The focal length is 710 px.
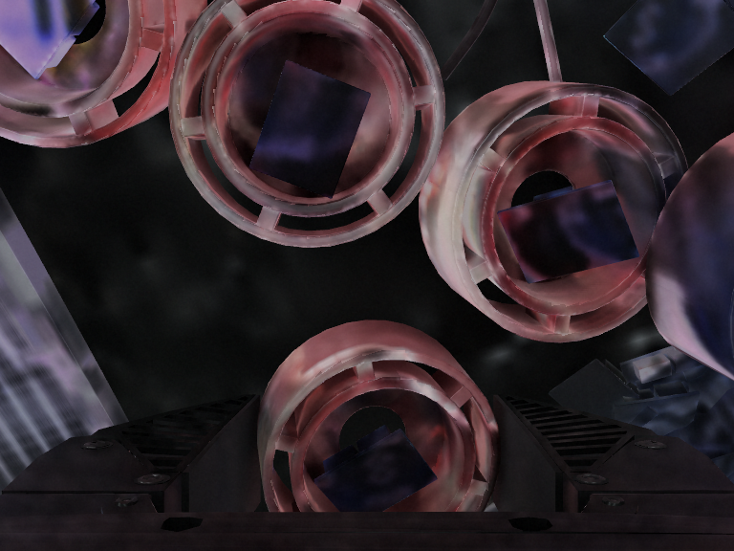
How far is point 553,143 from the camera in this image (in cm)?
15.9

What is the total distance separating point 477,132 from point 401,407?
70 millimetres

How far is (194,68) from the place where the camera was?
0.490ft

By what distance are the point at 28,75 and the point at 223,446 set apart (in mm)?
91

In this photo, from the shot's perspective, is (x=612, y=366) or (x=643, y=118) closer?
(x=643, y=118)

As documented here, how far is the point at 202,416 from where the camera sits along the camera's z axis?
159mm

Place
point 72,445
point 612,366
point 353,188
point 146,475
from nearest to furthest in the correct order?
point 146,475
point 72,445
point 353,188
point 612,366

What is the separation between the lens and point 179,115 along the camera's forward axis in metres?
0.141

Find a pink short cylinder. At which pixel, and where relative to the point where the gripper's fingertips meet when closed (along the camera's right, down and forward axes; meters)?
(396,469), offset (0.004, 0.001, -0.020)

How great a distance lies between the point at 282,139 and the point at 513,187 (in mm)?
53

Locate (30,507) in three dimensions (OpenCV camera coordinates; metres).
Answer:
(-0.046, 0.032, 0.099)

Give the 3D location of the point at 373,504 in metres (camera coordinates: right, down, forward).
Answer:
(0.002, 0.053, 0.166)

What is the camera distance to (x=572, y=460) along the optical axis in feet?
0.396

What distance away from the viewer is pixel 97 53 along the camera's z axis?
0.508 ft

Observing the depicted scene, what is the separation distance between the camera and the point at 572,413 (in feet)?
0.511

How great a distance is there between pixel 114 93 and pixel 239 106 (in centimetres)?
2.6

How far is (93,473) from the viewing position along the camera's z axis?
0.114m

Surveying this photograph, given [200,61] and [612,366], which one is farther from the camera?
[612,366]
